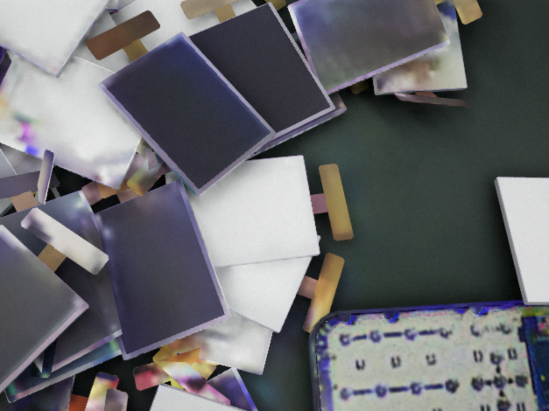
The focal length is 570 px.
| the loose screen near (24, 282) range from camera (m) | 0.158 |
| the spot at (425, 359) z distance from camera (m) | 0.177 |
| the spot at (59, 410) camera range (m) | 0.167 |
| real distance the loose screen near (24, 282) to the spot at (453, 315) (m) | 0.129 |
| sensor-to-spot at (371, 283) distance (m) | 0.191 |
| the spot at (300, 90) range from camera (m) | 0.197 |
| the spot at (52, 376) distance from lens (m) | 0.158 |
